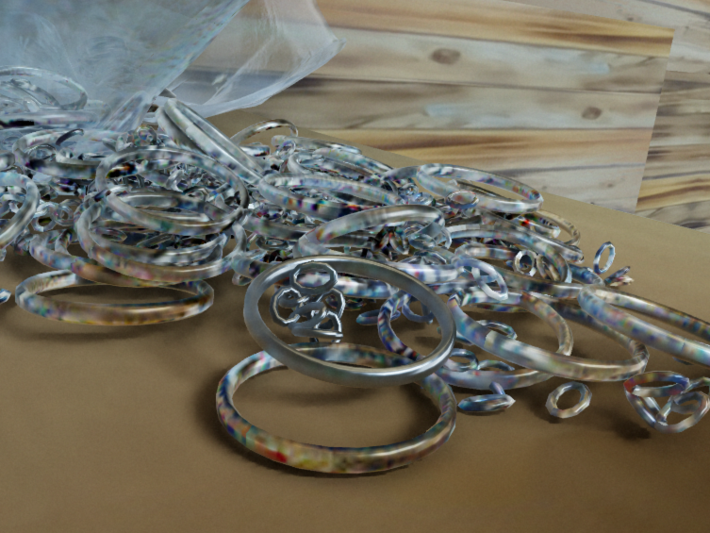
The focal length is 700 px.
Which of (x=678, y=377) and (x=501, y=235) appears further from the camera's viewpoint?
(x=501, y=235)

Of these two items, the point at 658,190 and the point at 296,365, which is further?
the point at 658,190

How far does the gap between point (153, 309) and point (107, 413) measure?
16 mm

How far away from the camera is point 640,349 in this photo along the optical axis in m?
0.083

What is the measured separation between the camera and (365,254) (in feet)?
0.386

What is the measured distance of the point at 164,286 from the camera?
0.339ft

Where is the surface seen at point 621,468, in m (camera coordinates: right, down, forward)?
(0.026, 0.019, 0.067)

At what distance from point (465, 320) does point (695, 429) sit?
27 millimetres

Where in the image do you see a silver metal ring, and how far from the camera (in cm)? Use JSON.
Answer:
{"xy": [440, 313], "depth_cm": 8.3}

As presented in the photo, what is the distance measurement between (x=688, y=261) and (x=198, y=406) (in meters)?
0.114

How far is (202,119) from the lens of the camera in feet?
0.473

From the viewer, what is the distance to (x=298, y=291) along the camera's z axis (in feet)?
0.283

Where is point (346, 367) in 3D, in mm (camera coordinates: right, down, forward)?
(-1, 10, 70)

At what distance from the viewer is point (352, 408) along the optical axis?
2.93 inches

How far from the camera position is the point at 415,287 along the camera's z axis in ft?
0.289

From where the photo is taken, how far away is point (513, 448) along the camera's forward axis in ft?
0.227

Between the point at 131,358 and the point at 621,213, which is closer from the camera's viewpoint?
the point at 131,358
